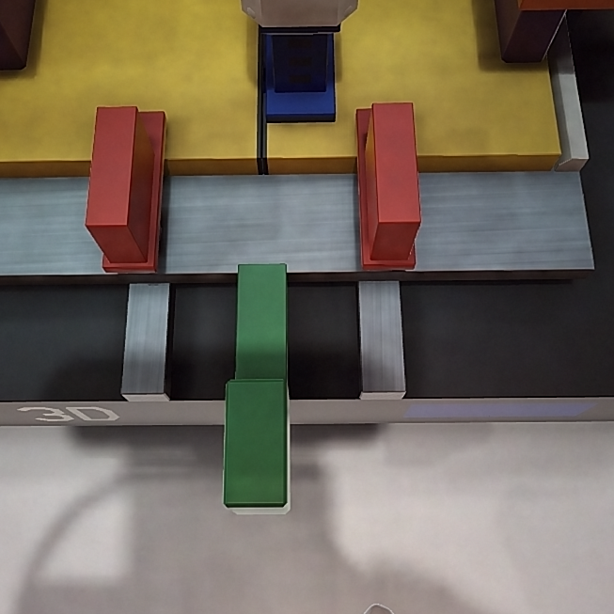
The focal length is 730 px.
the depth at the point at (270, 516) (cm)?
19.4 cm.
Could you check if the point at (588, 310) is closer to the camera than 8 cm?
Nope.
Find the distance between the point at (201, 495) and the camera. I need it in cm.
19.6 cm.
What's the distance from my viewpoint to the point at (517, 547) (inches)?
7.6 in.
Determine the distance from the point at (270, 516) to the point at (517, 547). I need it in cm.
6.5 cm.
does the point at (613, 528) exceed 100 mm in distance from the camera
Yep.
